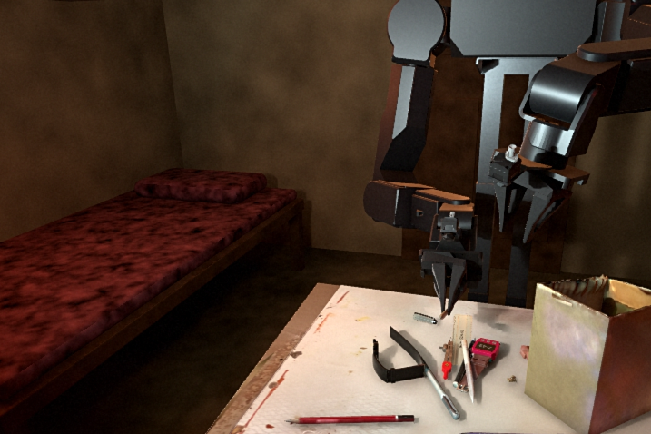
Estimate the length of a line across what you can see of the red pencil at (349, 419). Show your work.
Actual size ≈ 16.7 cm
Edge pixels: (284, 421), (414, 418)
Size in pixels = √((414 − 284)² + (421 − 418)²) = 130 px
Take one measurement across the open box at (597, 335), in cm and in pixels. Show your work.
Actual size ≈ 21.0 cm
Edge pixels: (574, 431), (611, 279)
Size in pixels = √((611 − 574)² + (431 − 279)²) = 156 px
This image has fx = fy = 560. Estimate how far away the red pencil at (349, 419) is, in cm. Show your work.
Depth = focal length × actual size ÷ size in pixels = 560 × 16.7 ÷ 130 = 71.9 cm
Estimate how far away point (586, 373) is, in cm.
66.1
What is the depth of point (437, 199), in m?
1.048
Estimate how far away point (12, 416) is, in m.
1.316
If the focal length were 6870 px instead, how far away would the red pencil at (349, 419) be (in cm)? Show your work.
Depth = focal length × actual size ÷ size in pixels = 6870 × 16.7 ÷ 130 = 882.5 cm
